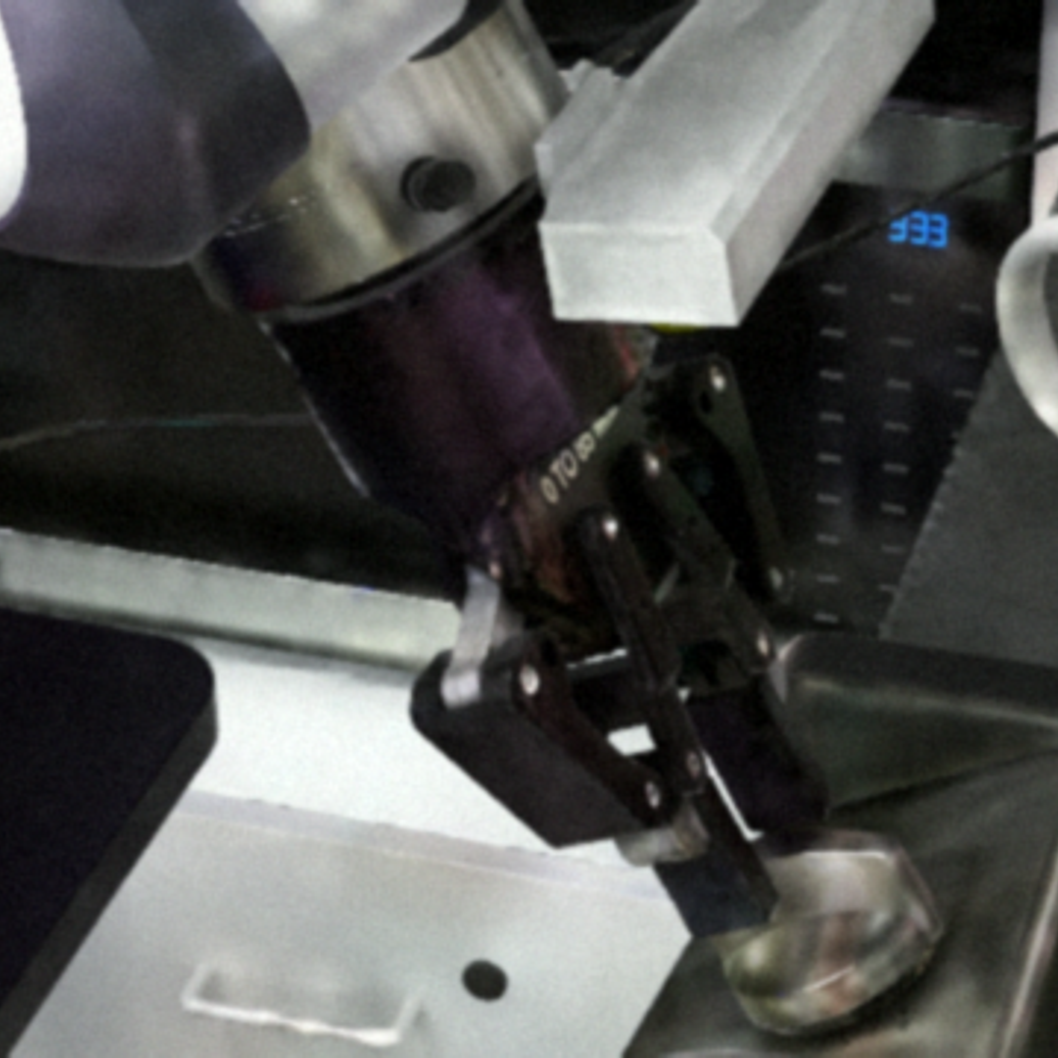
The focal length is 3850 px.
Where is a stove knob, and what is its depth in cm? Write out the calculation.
Position in the image: (797, 974)
Endpoints: (777, 834), (862, 1004)
Size in the image = √((862 − 777)² + (1004 − 834)²) = 190 px
Physical size ≈ 4.4 cm
Distance = focal length × physical size ÷ size in the image = 3850 × 4.4 ÷ 190 = 89.2 cm
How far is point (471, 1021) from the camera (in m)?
1.766
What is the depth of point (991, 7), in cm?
163.8
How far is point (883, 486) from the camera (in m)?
1.666
